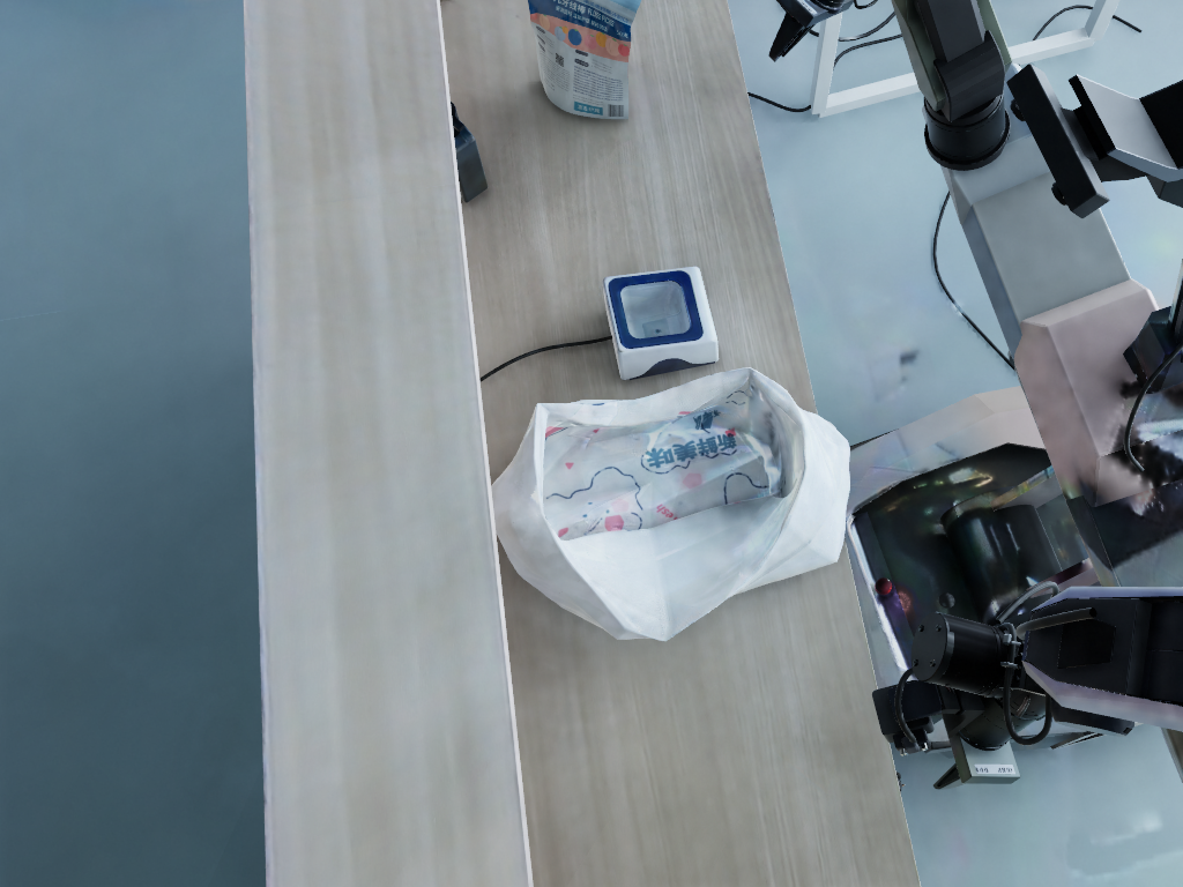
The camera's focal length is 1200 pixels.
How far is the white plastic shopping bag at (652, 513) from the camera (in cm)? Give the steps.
Physical size ≈ 35.5 cm
Opposite edges: (500, 540), (850, 479)
Size in the image = √((850 - 500)² + (540 - 479)²) = 355 px
Depth = focal length · physical size / size in the image = 1200 · 35.5 / 355 = 120.0 cm
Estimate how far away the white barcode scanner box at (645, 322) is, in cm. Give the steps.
Physical size ≈ 11.0 cm
Opposite edges: (610, 330), (710, 310)
Size in the image = √((710 - 610)² + (330 - 310)²) = 102 px
Depth = focal length · physical size / size in the image = 1200 · 11.0 / 102 = 129.4 cm
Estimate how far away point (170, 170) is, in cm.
237.3
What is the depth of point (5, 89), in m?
2.48
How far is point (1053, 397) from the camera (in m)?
1.22
